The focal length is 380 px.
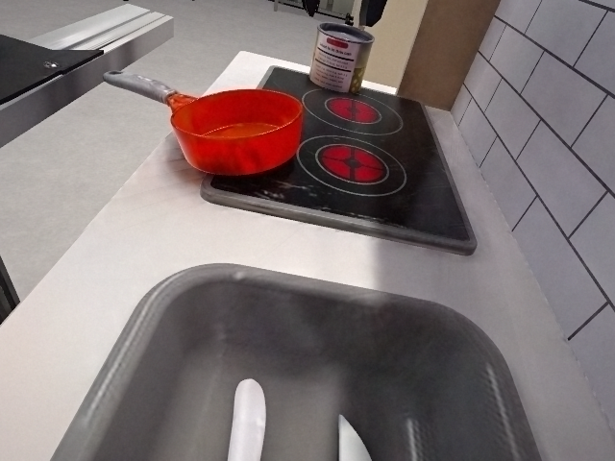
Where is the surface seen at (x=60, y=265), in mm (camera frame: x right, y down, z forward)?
(-117, 17, 189)

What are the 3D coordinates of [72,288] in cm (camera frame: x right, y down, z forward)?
(-10.6, 2.6, 18.0)

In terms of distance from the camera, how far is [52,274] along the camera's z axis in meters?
0.18

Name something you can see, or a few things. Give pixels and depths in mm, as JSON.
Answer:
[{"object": "orange pan", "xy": [213, 128], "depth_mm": 305}, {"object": "white spoon", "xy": [254, 413], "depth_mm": 193}, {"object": "knife", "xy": [349, 436], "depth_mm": 191}, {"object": "can", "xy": [332, 69], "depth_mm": 413}]

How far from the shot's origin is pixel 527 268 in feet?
0.84

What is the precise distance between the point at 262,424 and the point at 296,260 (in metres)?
0.09

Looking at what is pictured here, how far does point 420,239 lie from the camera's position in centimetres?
24.8

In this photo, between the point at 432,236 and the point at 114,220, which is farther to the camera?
the point at 432,236

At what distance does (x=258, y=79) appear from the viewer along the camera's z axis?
42.9cm

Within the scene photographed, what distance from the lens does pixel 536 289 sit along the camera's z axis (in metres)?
0.24

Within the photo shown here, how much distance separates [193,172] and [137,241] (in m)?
0.07

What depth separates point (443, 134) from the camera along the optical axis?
41.1 centimetres

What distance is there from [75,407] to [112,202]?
4.82 inches

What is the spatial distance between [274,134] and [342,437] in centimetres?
17.4

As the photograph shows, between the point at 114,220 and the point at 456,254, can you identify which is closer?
the point at 114,220

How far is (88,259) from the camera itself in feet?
0.64

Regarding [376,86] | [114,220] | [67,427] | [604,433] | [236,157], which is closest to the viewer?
[67,427]

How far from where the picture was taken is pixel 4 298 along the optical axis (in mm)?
396
